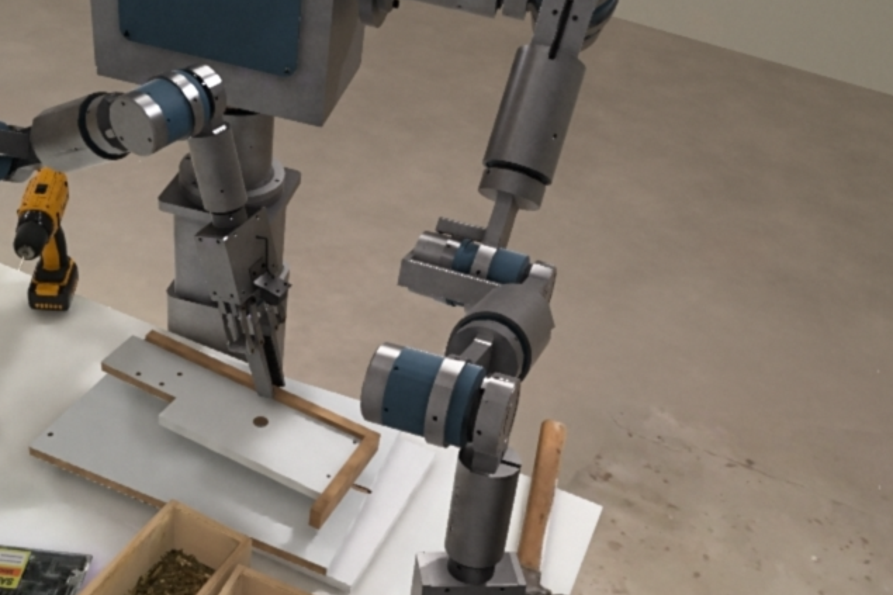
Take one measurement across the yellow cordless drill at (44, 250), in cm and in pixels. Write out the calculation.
Actual size ≈ 18.7 cm
Opposite edges: (35, 173), (51, 310)
Size in pixels = √((51 - 35)² + (310 - 173)²) = 138 px
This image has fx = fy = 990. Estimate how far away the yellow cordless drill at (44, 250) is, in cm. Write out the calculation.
Distance from the camera = focal length × actual size / size in pixels = 990 × 18.7 / 138 = 134.2 cm
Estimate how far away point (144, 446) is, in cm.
116.6
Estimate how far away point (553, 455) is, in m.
1.277
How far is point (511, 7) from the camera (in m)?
1.048
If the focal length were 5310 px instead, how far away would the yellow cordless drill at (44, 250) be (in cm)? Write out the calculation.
Distance from the camera = focal length × actual size / size in pixels = 5310 × 18.7 / 138 = 719.5 cm
